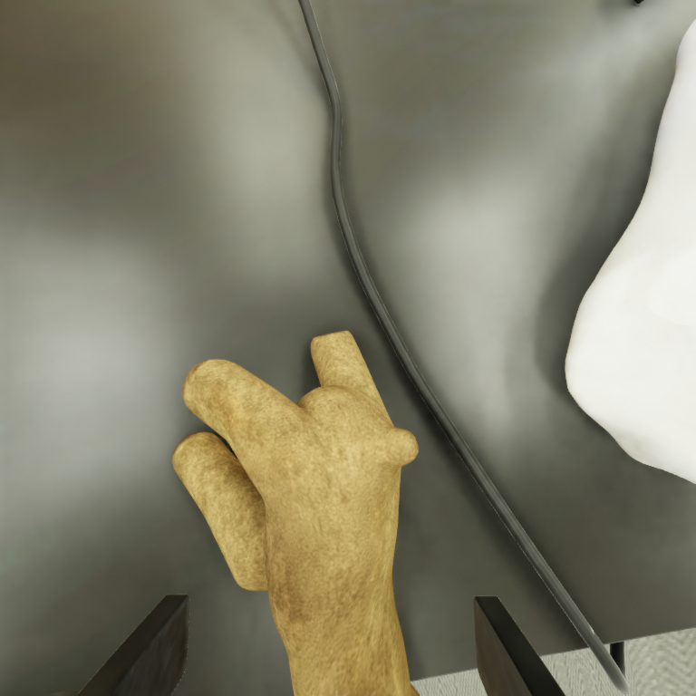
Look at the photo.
Seen from the camera, the black cable at [618, 673] lies at a depth of 0.153 m.
The distance between the lens and the brown plush animal at [296, 480] is 0.095 m.
From the viewpoint of this photo, the point at [84, 546] is 0.166 m away.
The point at [84, 546] and the black cable at [618, 673] sit about 0.295 m from each other.
Checking the point at [666, 418] against the point at [185, 223], the one with less depth is the point at [666, 418].
Measured in 3D, the distance from the point at [33, 43] to the brown plush animal at [296, 480] is 0.334 m.
Depth comparison of the point at [621, 67] and the point at [495, 548]: the farther is the point at [621, 67].
